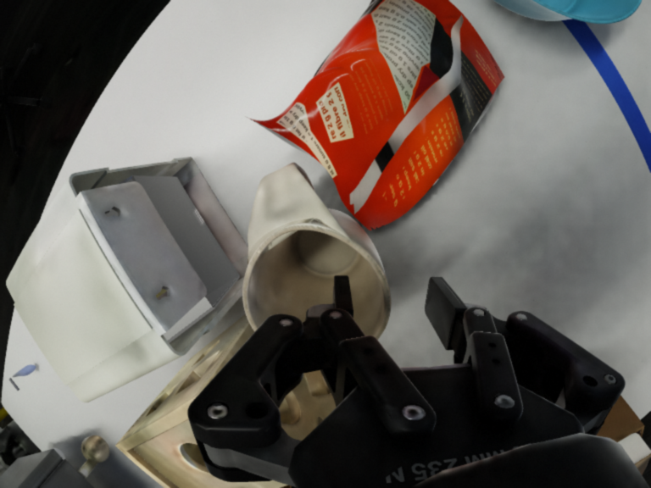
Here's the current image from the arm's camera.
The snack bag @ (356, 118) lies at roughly 167 mm from the camera.
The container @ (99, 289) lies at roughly 144 mm from the camera.
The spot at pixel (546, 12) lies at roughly 152 mm from the camera.
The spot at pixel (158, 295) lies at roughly 264 mm from the camera.
